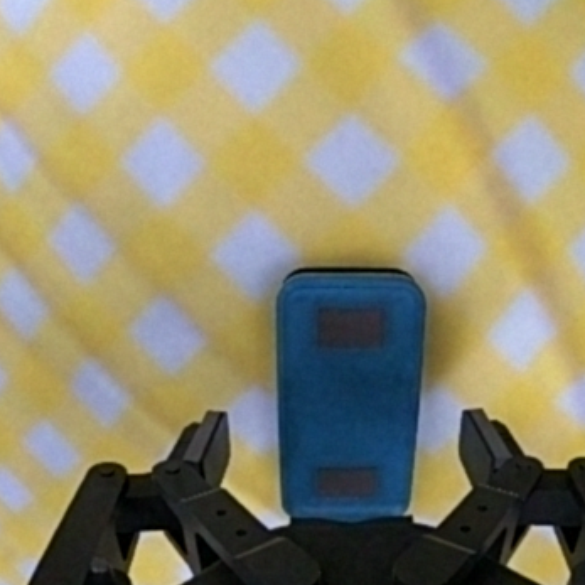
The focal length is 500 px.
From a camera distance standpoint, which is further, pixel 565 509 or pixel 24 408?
pixel 24 408

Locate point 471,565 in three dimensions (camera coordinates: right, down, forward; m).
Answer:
(0.036, 0.062, 0.094)

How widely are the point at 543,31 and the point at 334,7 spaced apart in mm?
90

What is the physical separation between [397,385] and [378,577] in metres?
0.096

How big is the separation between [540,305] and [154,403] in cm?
17.6

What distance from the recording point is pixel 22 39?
0.607 ft

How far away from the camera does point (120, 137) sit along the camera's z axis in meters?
0.193

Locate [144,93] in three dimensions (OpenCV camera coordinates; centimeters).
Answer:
(-6.3, -7.9, 18.7)

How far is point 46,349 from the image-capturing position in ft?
0.732

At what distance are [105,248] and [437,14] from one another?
171 mm

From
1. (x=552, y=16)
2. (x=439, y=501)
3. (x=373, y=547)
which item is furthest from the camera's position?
(x=439, y=501)

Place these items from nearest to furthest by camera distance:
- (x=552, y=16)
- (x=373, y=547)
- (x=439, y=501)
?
(x=373, y=547) < (x=552, y=16) < (x=439, y=501)

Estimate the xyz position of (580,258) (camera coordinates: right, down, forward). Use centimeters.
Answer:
(12.5, -0.9, 19.2)

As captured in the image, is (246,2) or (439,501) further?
(439,501)

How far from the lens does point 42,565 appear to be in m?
0.094

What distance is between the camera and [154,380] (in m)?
0.221

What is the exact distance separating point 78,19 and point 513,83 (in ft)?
0.626

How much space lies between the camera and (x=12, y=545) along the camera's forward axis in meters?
0.268

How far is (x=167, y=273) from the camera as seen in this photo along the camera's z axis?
20.7 centimetres

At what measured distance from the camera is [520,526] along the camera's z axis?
0.427ft

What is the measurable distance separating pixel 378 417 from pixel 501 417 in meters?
0.066

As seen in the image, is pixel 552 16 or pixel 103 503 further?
pixel 552 16

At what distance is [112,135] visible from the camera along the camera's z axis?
193 millimetres
